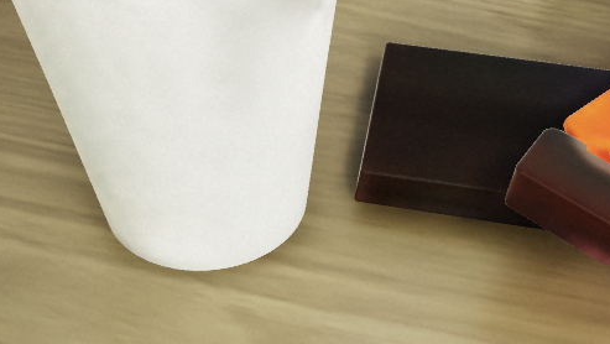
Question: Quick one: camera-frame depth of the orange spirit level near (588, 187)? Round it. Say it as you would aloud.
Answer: twenty-three centimetres

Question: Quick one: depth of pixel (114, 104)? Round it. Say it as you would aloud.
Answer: twenty-one centimetres

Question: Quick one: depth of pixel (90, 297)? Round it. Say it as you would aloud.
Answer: twenty-five centimetres

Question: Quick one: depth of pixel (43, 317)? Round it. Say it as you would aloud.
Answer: twenty-four centimetres

